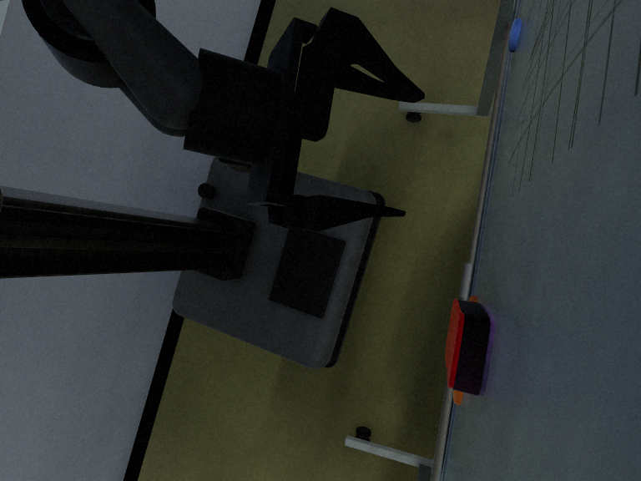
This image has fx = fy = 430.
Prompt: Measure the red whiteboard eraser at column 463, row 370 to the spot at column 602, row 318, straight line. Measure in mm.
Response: 165 mm

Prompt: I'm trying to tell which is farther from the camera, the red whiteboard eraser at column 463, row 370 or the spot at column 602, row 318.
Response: the red whiteboard eraser at column 463, row 370

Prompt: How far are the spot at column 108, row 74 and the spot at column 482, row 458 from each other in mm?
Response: 289 mm

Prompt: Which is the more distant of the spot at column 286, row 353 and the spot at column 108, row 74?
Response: the spot at column 286, row 353

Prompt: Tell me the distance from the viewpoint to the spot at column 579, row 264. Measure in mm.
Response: 127 mm

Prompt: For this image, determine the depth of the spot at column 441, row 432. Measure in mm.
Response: 657 mm

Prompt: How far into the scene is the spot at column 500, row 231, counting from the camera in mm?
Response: 306 mm

